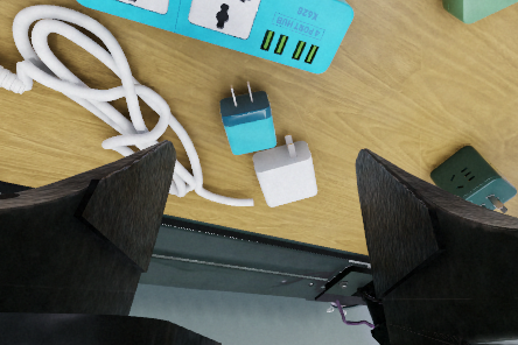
The estimated width of the white square charger plug at (275, 177) is 53 millimeters.
Checking the small blue charger plug at (245, 114) against the white square charger plug at (275, 177), the one with less depth is the small blue charger plug.
